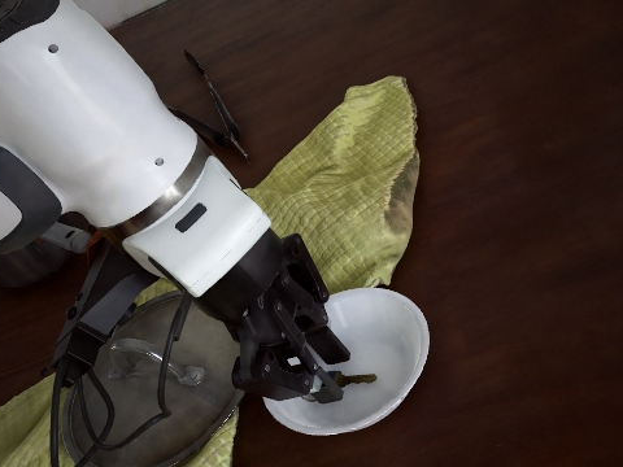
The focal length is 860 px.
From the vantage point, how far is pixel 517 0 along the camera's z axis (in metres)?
0.987

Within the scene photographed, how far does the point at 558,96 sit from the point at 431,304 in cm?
26.8

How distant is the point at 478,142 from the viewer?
0.830m

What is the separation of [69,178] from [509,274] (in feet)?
1.186

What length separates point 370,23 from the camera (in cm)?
109.0

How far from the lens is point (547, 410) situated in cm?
58.8

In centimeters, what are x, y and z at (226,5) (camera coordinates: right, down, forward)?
(-13.0, -34.9, 132.0)

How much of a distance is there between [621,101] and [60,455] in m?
0.586

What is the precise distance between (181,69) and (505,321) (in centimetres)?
72.0

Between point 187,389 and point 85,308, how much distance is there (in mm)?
176

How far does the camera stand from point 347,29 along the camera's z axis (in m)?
1.106

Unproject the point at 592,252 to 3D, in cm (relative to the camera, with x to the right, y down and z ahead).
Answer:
(21.9, 1.5, 67.3)

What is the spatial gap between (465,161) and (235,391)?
0.309m

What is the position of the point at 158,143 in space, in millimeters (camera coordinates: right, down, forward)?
(-90, -53, 508)

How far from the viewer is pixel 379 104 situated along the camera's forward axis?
919 mm

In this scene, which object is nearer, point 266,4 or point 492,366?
point 492,366

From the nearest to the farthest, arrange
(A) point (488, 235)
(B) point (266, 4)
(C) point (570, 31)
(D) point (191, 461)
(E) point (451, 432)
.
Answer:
1. (E) point (451, 432)
2. (D) point (191, 461)
3. (A) point (488, 235)
4. (C) point (570, 31)
5. (B) point (266, 4)

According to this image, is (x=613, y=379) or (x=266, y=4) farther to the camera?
(x=266, y=4)

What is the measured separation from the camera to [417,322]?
25.53 inches

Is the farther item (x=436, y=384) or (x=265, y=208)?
(x=265, y=208)

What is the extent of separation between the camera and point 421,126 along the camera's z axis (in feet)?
2.908

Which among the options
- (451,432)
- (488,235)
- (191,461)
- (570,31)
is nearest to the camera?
(451,432)

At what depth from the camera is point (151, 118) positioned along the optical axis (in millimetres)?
503
